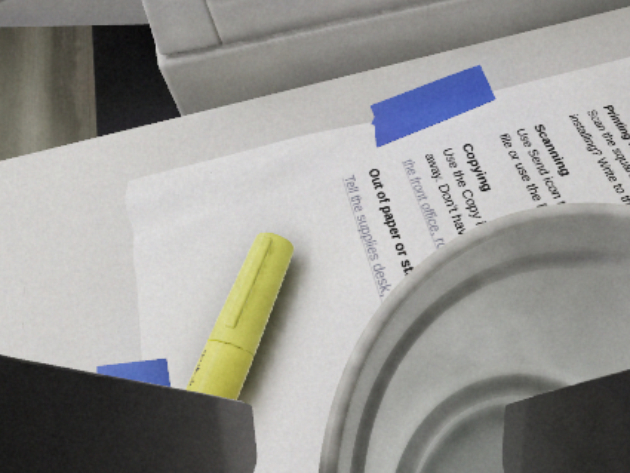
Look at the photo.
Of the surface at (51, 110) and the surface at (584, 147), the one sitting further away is the surface at (51, 110).
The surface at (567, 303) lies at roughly 12 centimetres from the camera.
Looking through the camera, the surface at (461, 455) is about 17 centimetres away.
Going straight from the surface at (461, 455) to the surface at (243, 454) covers 10 centimetres.
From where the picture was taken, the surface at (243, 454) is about 9 centimetres away.
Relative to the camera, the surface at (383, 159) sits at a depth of 24 centimetres.
